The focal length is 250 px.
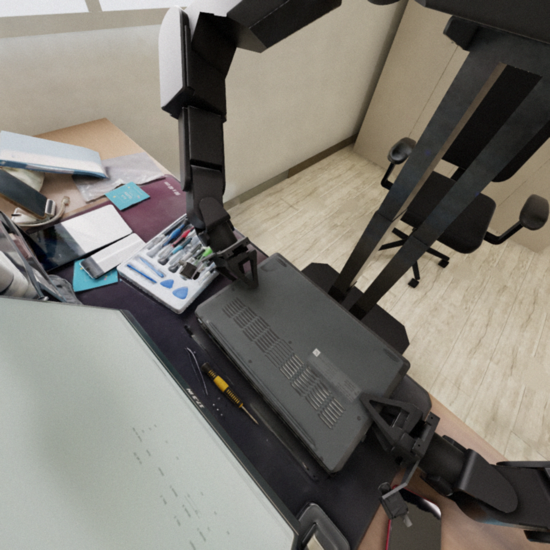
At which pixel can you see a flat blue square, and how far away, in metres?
[123, 201], 0.704 metres

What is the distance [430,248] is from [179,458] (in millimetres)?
1880

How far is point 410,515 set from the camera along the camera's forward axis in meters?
0.385

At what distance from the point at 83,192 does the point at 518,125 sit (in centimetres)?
96.3

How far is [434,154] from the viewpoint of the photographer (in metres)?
0.430

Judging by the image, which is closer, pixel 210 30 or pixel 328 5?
pixel 328 5

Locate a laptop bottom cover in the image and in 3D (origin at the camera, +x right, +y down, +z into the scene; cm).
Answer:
(311, 352), at (6.9, 14.4, 45.8)

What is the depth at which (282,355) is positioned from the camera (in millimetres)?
451

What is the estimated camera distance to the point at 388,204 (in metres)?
0.542

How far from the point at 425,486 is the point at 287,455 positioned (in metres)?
0.237

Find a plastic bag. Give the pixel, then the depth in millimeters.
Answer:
[117, 168], 785 millimeters

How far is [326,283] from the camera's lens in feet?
4.148

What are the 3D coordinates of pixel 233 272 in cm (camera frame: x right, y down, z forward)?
(-8.0, -0.6, 47.5)

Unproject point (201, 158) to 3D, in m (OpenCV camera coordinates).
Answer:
(-0.136, -0.216, 0.457)

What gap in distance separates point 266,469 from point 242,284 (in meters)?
0.330

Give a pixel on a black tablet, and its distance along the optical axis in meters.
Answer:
(79, 240), 0.606 meters

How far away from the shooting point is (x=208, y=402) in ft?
1.472

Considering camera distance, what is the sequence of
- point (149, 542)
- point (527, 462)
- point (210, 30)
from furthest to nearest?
point (210, 30) > point (527, 462) > point (149, 542)

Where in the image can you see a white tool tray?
(156,253)

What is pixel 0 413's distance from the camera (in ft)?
0.612

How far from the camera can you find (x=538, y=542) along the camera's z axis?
29.2 centimetres

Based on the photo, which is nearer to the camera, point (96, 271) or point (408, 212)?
point (96, 271)
